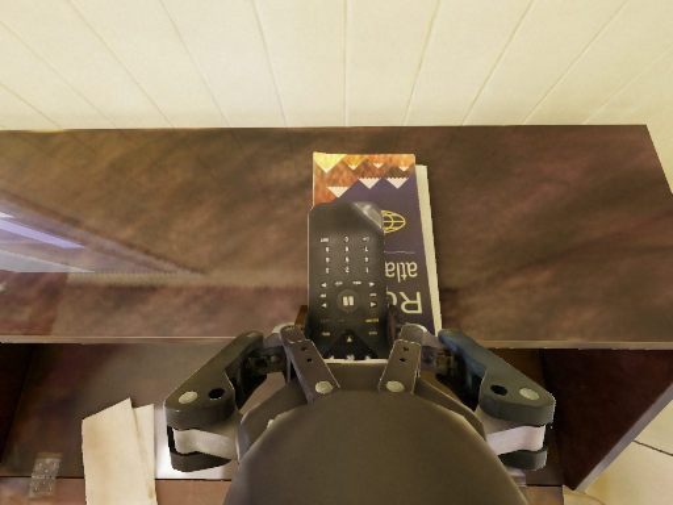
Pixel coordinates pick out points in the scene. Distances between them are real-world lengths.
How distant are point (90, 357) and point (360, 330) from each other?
0.616 m

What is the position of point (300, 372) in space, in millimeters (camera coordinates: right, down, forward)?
(-14, 47, 106)

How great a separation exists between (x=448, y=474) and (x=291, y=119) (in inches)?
16.10

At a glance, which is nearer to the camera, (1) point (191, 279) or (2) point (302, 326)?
(2) point (302, 326)

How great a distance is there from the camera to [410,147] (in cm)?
34.5

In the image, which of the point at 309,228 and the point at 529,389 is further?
the point at 309,228

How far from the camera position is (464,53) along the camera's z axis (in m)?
0.288

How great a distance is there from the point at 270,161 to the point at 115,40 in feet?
0.614

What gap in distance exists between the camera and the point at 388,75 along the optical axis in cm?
31.4

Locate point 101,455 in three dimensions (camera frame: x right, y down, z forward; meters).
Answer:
(-0.406, 0.351, 0.470)

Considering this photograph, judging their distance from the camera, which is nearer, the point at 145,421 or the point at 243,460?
the point at 243,460

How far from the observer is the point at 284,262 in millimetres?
306

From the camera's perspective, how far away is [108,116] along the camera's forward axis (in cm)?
37.7

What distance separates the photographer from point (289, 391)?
0.342ft

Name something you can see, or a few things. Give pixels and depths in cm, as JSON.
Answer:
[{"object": "beige folded paper", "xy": [130, 434], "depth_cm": 48.0}]

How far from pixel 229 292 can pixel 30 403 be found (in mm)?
546

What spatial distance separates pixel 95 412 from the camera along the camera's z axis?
49.6 centimetres

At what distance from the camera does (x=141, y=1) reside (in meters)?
0.246
